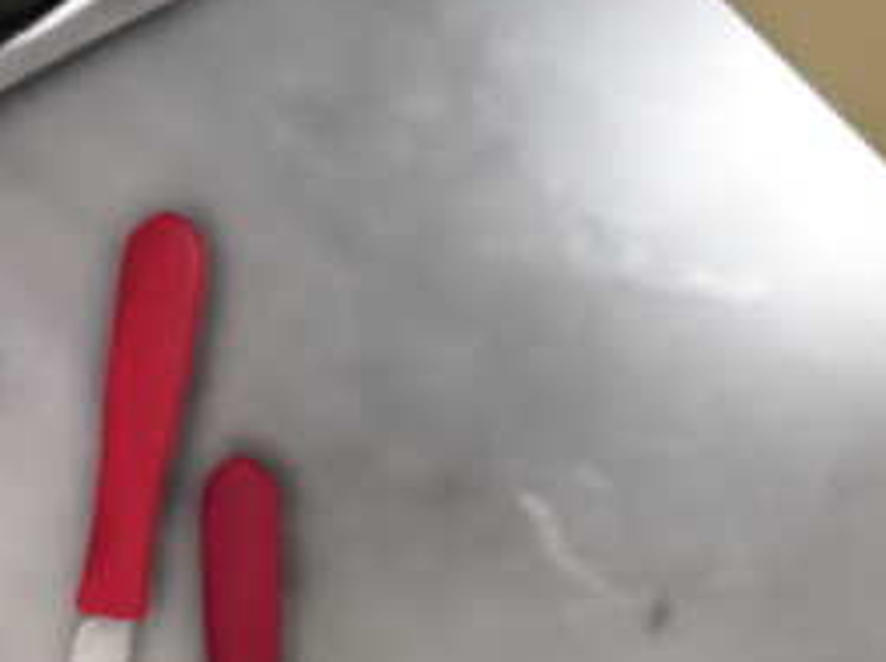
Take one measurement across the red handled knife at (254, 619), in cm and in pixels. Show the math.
Actual size ≈ 1.9 cm
Endpoints: (203, 619), (282, 619)
Apparent size = 282 − 203 = 79 px
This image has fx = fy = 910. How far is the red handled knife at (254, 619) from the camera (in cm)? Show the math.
Depth = focal length × actual size / apparent size = 910 × 1.9 / 79 = 21.9 cm
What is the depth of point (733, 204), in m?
0.22
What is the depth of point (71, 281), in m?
0.22
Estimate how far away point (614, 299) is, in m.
0.22
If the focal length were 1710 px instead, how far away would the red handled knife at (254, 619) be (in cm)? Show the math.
Depth = focal length × actual size / apparent size = 1710 × 1.9 / 79 = 41.1 cm
